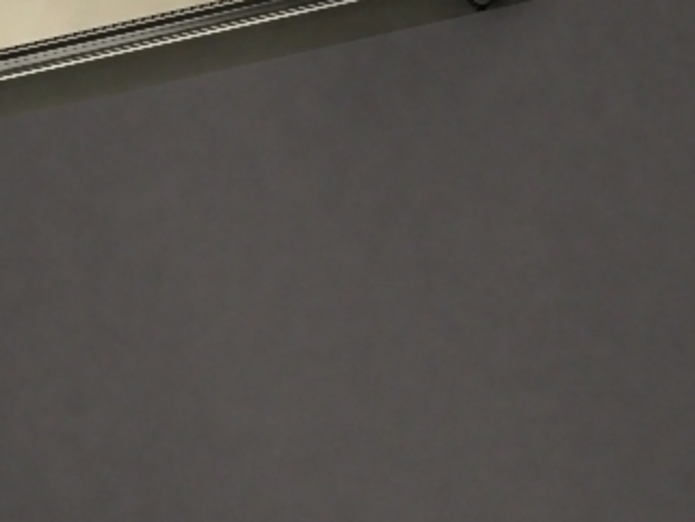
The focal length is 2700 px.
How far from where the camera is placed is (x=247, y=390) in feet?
2.432

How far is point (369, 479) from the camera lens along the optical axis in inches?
29.03

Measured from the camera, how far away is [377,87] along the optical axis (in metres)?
0.763

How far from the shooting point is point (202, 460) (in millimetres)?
736

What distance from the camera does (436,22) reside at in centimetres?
76.9

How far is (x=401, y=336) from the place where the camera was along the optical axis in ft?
2.451

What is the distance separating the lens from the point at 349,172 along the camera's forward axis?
2.484ft

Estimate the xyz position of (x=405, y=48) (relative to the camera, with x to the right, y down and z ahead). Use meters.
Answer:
(0.017, -0.060, 0.766)

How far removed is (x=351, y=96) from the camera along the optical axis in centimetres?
76.2

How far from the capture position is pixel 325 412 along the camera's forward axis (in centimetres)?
74.1

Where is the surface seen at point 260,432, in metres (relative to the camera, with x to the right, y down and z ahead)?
(-0.024, 0.047, 0.739)

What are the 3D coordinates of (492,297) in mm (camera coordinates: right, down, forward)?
(40, 10, 751)
